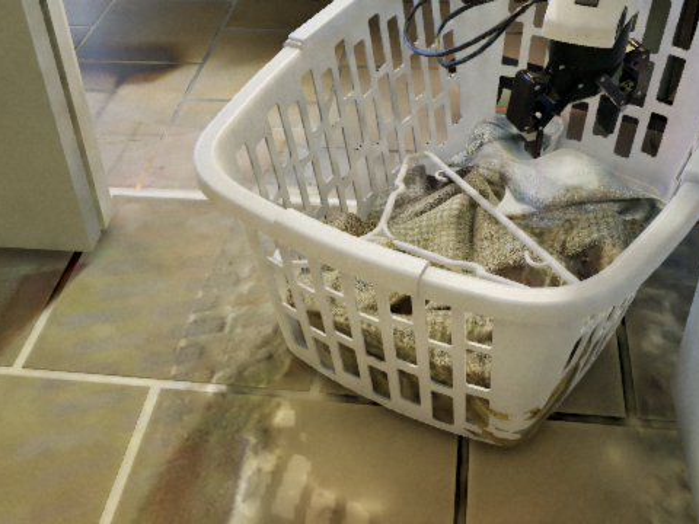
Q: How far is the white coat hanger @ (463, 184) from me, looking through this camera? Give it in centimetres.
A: 97.8
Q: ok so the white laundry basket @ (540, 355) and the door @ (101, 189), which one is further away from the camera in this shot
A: door
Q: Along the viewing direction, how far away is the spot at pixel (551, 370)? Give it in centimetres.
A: 73.4
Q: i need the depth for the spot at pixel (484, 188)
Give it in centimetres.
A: 100.9
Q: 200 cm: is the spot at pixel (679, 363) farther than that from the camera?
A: no
